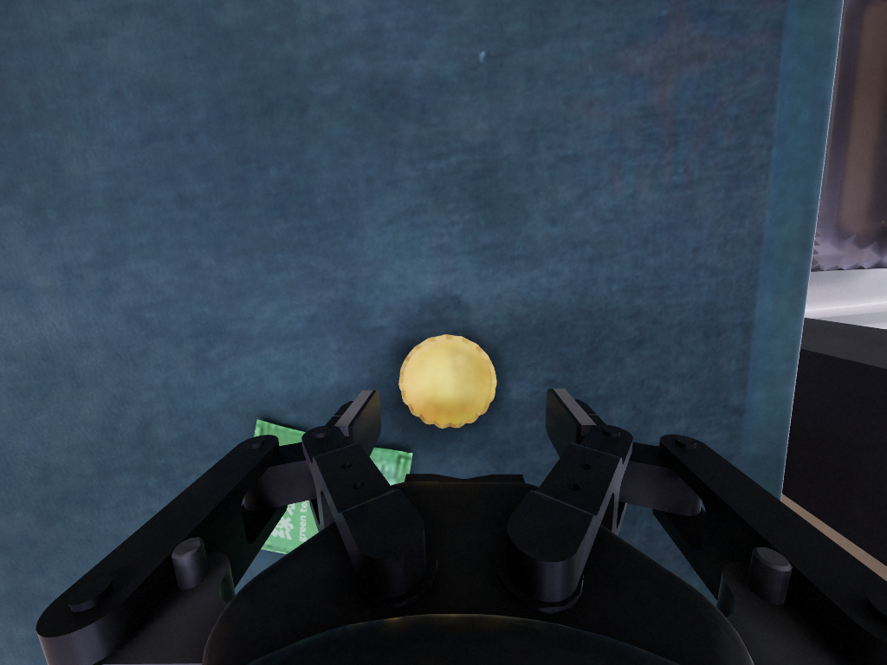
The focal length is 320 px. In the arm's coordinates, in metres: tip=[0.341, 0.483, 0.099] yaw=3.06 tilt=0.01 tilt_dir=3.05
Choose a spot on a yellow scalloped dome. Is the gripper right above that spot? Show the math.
Yellow scalloped dome: pixel (448, 374)
Going straight down, the gripper lands at: (461, 389)
Offset right in the image: about -0.008 m
Offset up in the image: about 0.007 m
Image right, in the arm's axes = (cos(yaw), sin(yaw)) = (cos(3.06), sin(3.06)) = (-0.997, 0.082)
Image up, in the arm's axes = (-sin(yaw), cos(yaw)) = (-0.082, -0.997)
Move = offset right * image right + offset up * image up = -0.008 * (-0.997, 0.082) + 0.007 * (-0.082, -0.997) = (0.007, -0.008) m
New position = tip + move = (0.341, 0.483) + (0.007, -0.008) = (0.348, 0.475) m
Distance to move = sqrt(0.007^2 + (-0.008)^2) = 0.011 m
Lined up (within 0.02 m)? 0.011 < 0.02, so yes
